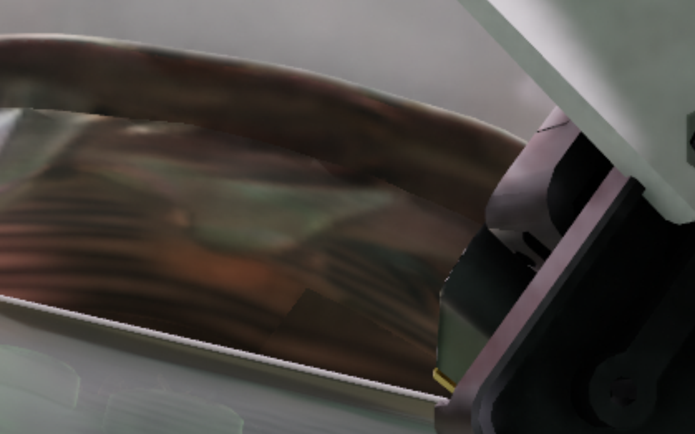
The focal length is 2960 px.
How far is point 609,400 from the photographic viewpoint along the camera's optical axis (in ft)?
0.786

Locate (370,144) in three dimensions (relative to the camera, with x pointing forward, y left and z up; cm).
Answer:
(38.9, -0.3, 0.9)

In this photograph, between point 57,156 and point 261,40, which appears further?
point 261,40

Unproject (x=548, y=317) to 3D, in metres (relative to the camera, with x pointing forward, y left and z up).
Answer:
(0.239, -0.016, -0.008)

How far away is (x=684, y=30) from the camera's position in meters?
0.239

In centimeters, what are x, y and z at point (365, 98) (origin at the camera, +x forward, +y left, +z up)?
(39.1, -0.2, 1.6)

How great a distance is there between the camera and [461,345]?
0.952ft

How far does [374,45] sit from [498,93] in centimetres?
2.1

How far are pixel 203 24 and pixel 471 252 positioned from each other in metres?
0.198

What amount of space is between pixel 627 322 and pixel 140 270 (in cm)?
19.9

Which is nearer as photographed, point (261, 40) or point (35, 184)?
point (35, 184)

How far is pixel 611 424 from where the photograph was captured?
0.240 meters

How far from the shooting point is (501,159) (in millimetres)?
391

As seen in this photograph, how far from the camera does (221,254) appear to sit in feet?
1.409

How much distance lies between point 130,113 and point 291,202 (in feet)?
0.098

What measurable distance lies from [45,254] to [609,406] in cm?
20.5

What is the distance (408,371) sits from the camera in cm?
43.5

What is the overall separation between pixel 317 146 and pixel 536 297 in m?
0.151

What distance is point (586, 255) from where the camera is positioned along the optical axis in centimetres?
24.0

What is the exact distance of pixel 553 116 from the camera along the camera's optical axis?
0.882ft
